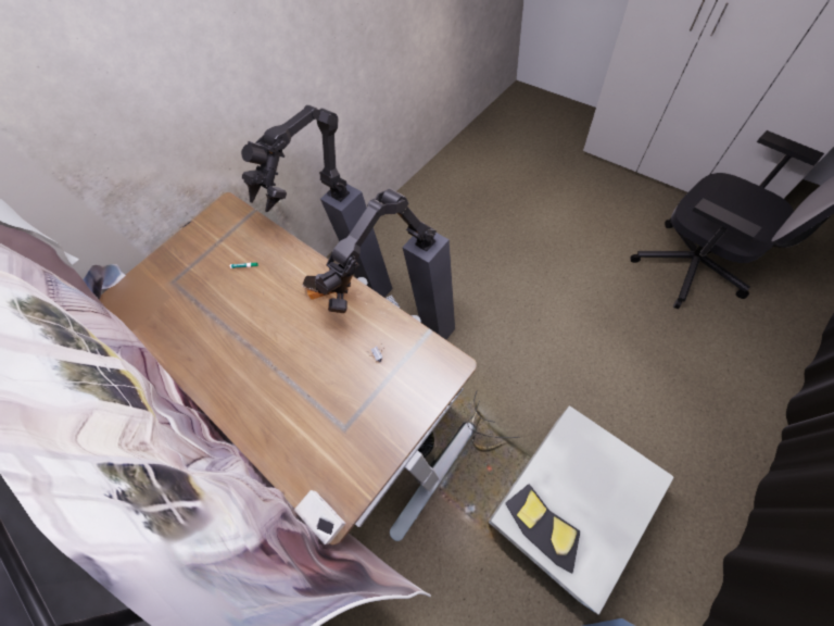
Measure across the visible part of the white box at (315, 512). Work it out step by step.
True size ~ 14.4 cm
Endpoints: (303, 499), (336, 535)
Apparent size = sqrt((336 - 303)**2 + (535 - 499)**2) = 49 px
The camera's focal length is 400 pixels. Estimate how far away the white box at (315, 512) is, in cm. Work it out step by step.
Depth = focal length * true size / apparent size = 400 * 14.4 / 49 = 117.6 cm
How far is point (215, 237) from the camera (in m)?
1.835
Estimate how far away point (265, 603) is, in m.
0.668
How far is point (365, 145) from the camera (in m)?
2.522
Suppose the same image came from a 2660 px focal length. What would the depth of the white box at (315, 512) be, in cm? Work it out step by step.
Depth = focal length * true size / apparent size = 2660 * 14.4 / 49 = 781.7 cm
